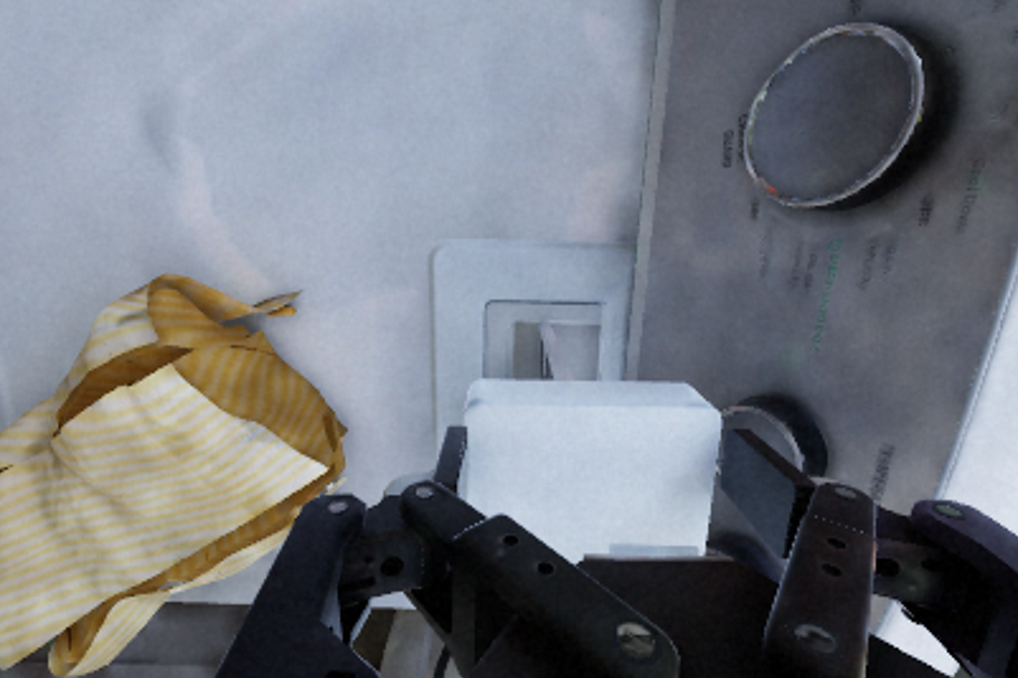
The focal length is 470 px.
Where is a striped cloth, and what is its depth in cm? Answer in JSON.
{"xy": [166, 440], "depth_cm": 27.0}
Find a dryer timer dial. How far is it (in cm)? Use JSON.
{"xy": [872, 115], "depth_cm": 17.7}
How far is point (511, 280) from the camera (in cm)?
33.1
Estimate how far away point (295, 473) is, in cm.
30.6
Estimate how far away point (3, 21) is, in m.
0.296
